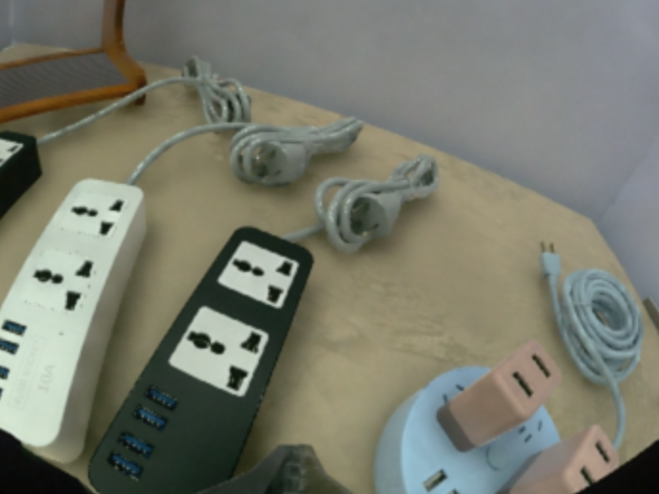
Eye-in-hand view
Q1. the depth at the white power strip near 64,299? Report lengths in cm. No need to be exact.
A1. Roughly 12 centimeters.

Q2. Could you figure out which of the wooden shelf rack near 92,75 and the pink plug near 489,416 is farther away?
A2. That would be the wooden shelf rack.

Q3. What's the z-distance of the black power strip near 240,343 from the camera? Report lengths in cm. No need to be exact.
A3. 14 centimeters.

Q4. Give me the depth of the spot at 261,314. Report lengths in cm. No need to be exact.
A4. Its depth is about 16 centimeters.

Q5. Determine whether the spot at 127,146 is positioned farther from the camera than the spot at 652,85. (yes/no)
A5. no

Q6. Estimate the camera's range to the spot at 330,134. Report lengths in cm. No need to be exact.
A6. Close to 31 centimeters.

Q7. The spot at 456,420 or the spot at 246,303, farther from camera?
A7. That's the spot at 246,303.

